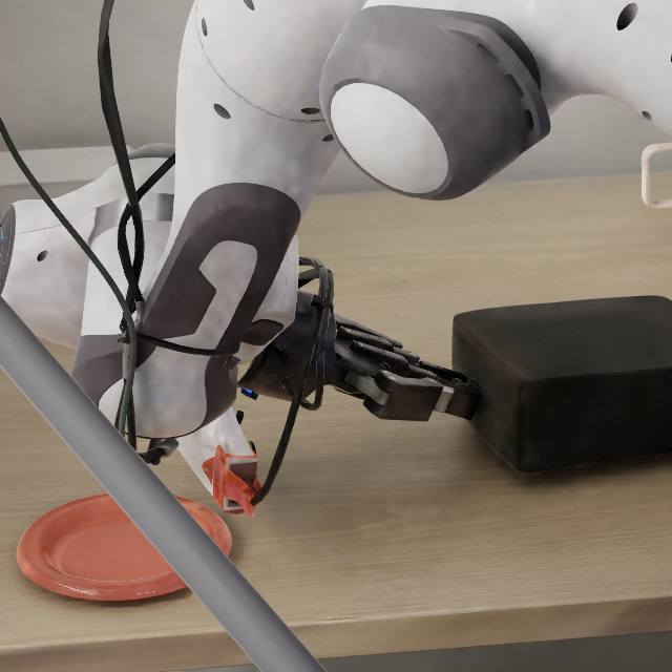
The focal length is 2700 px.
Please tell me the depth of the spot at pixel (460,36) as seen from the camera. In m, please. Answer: In this image, the depth of the spot at pixel (460,36) is roughly 1.26 metres.
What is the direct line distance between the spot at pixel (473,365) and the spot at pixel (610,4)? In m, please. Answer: A straight line from the spot at pixel (473,365) to the spot at pixel (610,4) would be 0.67 metres long.
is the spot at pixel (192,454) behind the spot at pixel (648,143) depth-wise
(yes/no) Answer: no
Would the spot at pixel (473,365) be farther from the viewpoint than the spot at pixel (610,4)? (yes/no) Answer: yes
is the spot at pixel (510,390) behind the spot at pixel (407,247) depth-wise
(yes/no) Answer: no
